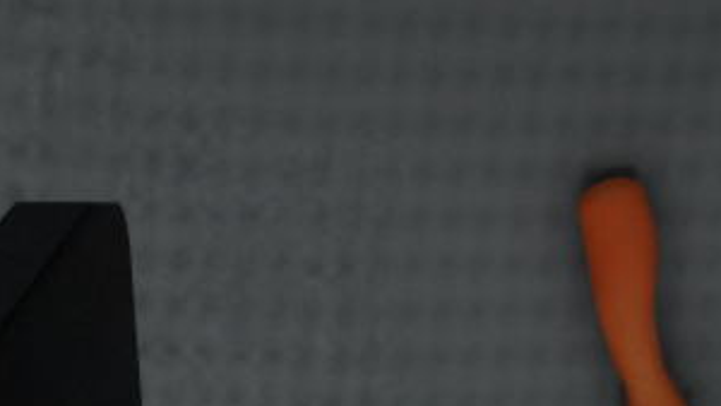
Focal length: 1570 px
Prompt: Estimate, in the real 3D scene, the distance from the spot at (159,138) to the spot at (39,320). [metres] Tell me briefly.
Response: It's about 0.28 m.

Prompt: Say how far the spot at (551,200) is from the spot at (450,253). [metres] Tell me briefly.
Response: Around 0.03 m, point to point.

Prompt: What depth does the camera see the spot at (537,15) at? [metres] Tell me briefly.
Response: The spot at (537,15) sits about 0.36 m away.

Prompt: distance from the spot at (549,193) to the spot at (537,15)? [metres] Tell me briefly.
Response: That's roughly 0.04 m.

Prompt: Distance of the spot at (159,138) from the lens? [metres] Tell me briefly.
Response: Depth: 0.37 m.

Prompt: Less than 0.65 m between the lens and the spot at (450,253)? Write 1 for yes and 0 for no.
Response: 1

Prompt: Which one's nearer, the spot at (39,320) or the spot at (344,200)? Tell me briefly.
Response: The spot at (39,320) is closer.

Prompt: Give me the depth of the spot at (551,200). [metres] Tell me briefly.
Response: The depth is 0.37 m.

